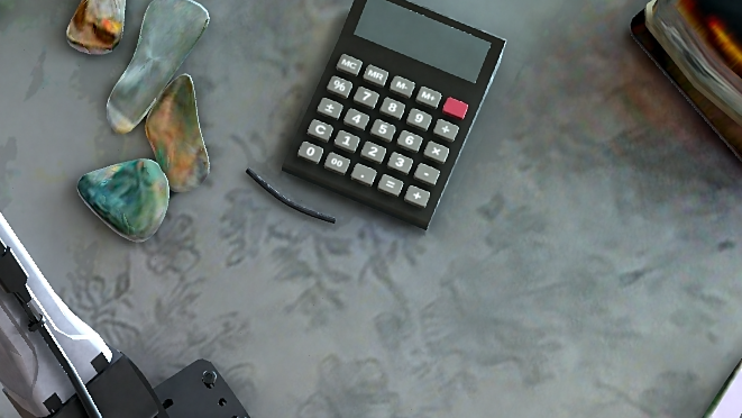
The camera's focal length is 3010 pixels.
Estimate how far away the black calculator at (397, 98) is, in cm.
216.3
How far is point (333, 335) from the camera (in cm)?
210.4
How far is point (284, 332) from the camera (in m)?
2.103
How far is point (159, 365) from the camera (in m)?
2.091
